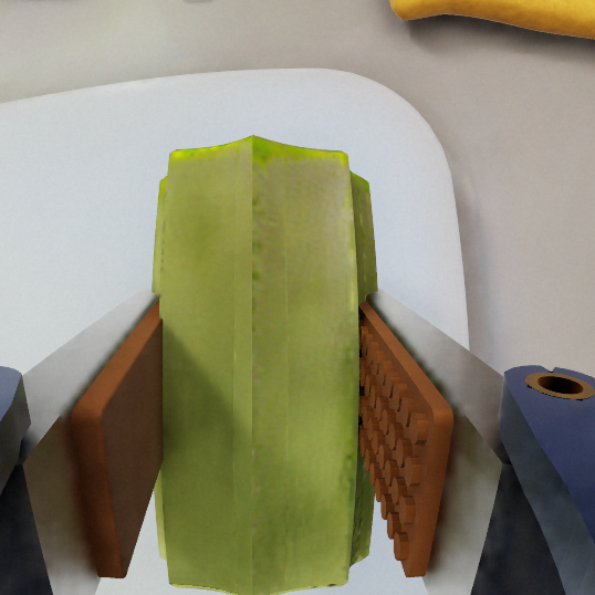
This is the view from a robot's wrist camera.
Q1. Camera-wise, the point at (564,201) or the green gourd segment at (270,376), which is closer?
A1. The green gourd segment at (270,376).

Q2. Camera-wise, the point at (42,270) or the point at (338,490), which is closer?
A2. The point at (338,490).

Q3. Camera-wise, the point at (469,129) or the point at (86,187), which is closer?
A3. The point at (86,187).

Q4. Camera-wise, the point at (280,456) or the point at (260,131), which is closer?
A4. The point at (280,456).

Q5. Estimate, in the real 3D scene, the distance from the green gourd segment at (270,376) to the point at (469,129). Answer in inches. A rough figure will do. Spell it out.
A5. Six inches.

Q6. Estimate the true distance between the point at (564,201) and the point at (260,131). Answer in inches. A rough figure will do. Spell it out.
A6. Four inches.

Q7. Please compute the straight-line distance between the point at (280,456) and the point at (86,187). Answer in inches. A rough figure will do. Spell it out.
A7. Four inches.

